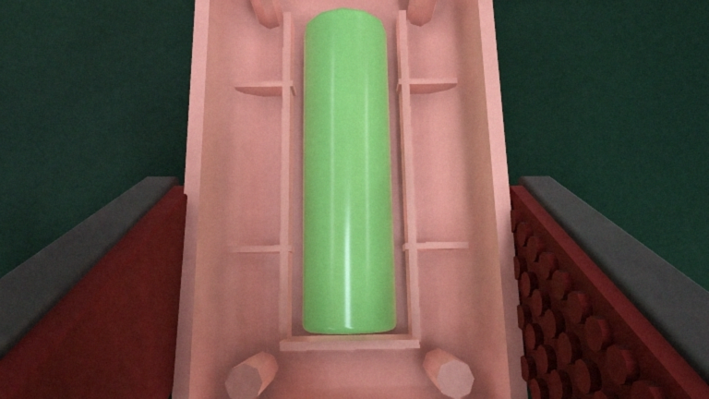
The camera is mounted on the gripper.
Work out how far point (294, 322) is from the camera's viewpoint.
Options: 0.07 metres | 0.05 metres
0.07 metres
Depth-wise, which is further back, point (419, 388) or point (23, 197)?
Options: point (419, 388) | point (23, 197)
point (23, 197)
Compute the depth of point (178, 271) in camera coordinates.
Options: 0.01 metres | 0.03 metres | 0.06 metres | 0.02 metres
0.06 metres
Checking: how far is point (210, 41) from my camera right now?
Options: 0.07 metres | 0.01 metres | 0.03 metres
0.07 metres
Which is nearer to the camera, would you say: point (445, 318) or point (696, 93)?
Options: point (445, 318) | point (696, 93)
point (445, 318)
